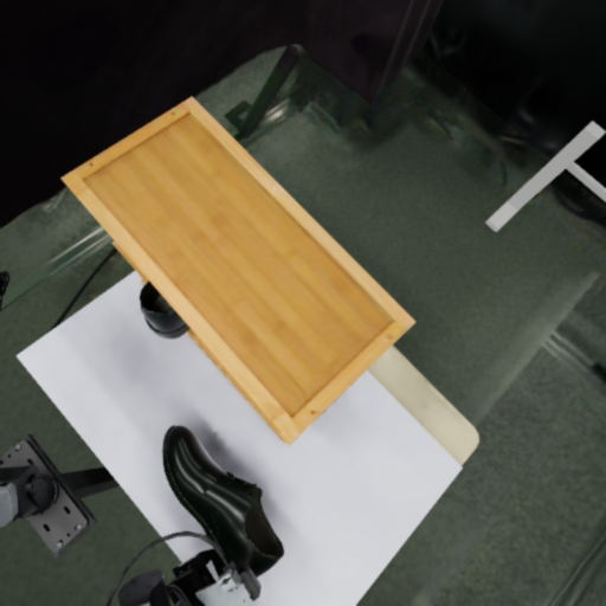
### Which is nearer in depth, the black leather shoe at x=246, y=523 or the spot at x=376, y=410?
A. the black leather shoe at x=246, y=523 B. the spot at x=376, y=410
A

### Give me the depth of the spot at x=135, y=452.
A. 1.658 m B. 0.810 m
B

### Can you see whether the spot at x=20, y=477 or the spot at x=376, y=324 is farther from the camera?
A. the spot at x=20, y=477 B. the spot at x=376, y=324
A

